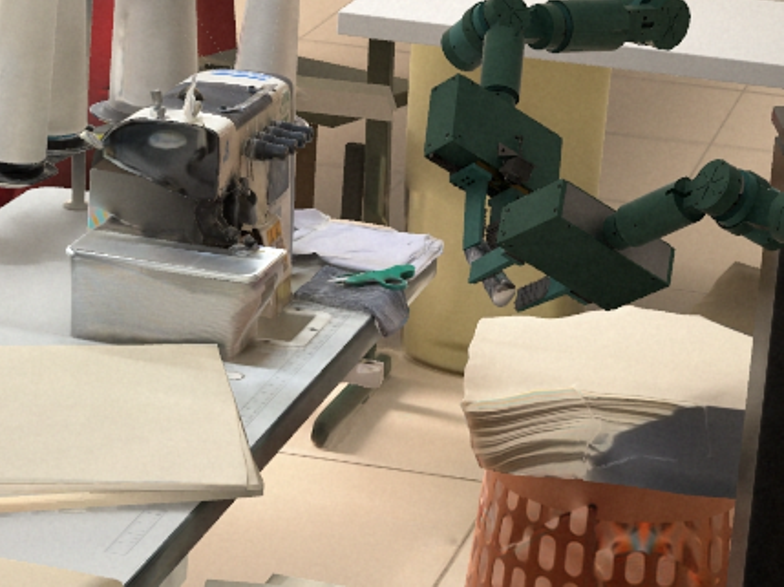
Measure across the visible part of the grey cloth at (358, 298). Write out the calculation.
True span ≈ 12.1 cm
Edges: (311, 278), (407, 319)
Span in the image = √((407 - 311)² + (319 - 278)²) = 104 px
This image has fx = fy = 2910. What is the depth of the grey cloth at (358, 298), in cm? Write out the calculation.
Depth = focal length · true span / span in the image = 2910 · 12.1 / 104 = 338.6 cm
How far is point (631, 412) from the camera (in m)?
3.487
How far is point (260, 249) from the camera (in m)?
3.135
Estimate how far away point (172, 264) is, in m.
3.065
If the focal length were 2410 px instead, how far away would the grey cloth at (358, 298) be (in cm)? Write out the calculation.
Depth = focal length · true span / span in the image = 2410 · 12.1 / 104 = 280.4 cm
